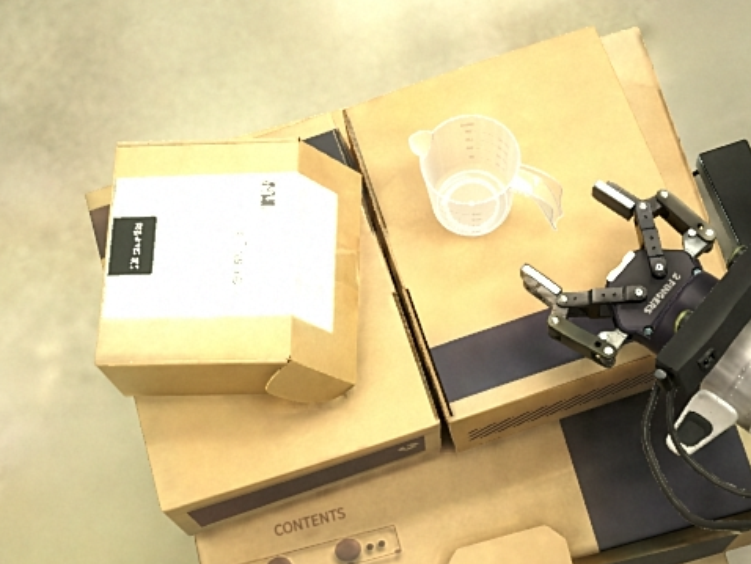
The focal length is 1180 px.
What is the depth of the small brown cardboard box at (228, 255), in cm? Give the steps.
Real size ≈ 21.5 cm
Endpoints: (224, 394), (233, 138)
Size in pixels = sqrt((233 - 224)^2 + (394 - 138)^2) = 256 px
Distance = focal length * real size / size in pixels = 1180 * 21.5 / 256 = 99.1 cm
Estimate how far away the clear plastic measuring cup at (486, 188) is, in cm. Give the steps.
Real size ≈ 9.7 cm
Endpoints: (481, 116), (490, 230)
Size in pixels = sqrt((490 - 481)^2 + (230 - 116)^2) = 114 px
Distance = focal length * real size / size in pixels = 1180 * 9.7 / 114 = 100.4 cm
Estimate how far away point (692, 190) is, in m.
1.141
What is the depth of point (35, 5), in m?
2.073
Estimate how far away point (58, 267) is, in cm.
189.6
